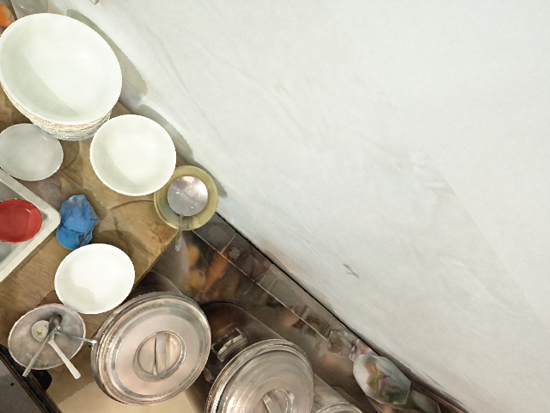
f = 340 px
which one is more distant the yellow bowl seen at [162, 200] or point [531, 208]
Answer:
The yellow bowl seen at [162, 200].
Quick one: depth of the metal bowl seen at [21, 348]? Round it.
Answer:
78 cm.
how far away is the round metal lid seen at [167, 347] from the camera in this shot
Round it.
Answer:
95 cm.
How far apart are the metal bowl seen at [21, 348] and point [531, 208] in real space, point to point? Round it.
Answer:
99 cm.
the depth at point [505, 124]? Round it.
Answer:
27 cm.
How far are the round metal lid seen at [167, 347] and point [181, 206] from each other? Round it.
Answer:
39 cm.
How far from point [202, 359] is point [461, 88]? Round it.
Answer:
98 cm.
